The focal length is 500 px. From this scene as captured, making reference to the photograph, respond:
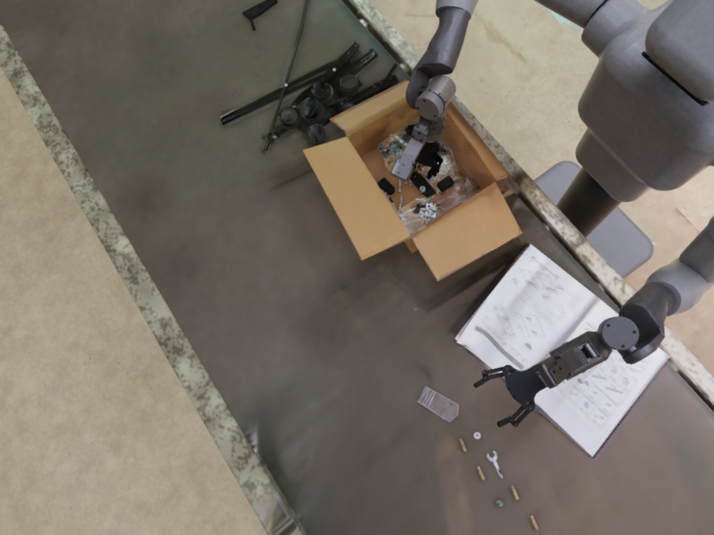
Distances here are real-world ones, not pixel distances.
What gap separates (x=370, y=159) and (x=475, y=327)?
0.52 m

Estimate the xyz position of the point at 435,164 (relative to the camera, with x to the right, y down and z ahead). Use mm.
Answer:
(190, -249, 1212)

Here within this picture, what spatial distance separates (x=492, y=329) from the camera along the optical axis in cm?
119.5

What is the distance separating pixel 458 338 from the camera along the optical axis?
1.20 m

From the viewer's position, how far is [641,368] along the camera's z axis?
1.13 meters

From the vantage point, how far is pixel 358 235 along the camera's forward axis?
113.0 centimetres

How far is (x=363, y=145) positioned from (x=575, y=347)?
73.7 cm

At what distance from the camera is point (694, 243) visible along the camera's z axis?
38.44 inches

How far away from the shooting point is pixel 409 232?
4.144ft

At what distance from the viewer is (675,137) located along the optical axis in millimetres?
810

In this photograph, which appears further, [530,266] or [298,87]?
[298,87]

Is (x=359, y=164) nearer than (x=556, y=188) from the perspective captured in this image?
Yes

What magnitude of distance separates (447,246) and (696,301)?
0.50m

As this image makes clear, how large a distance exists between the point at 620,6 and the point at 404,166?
48.3cm

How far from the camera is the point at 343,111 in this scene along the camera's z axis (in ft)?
4.53

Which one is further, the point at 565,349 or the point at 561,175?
the point at 561,175

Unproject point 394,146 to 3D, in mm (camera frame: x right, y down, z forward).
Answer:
(99, -320, 1321)
